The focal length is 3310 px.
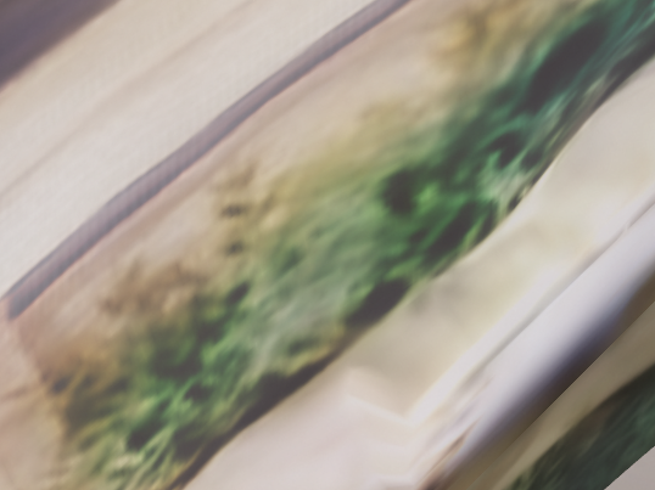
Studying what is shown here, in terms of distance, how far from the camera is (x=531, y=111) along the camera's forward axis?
78.6 cm

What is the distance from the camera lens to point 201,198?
72.1 centimetres

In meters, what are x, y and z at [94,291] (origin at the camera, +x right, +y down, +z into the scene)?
(-0.050, 0.010, 0.714)

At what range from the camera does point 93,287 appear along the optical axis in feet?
2.34

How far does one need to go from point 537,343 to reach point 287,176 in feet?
0.49

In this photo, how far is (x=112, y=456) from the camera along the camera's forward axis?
29.65 inches

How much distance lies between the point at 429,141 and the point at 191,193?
7.2 cm

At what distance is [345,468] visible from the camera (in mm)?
840

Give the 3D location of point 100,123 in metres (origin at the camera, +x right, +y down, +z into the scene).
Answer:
(-0.045, -0.024, 0.650)

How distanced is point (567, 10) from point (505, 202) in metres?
0.07

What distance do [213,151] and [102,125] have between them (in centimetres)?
6.0

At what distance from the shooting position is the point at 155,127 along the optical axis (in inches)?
26.36

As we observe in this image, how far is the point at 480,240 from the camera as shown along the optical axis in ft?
2.68

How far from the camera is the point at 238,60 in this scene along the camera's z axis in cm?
67.1

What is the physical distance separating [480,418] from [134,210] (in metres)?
0.20

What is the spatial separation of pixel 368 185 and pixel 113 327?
73 millimetres

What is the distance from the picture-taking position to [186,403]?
76.6 cm

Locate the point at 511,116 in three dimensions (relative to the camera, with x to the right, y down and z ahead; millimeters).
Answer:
(43, -30, 780)
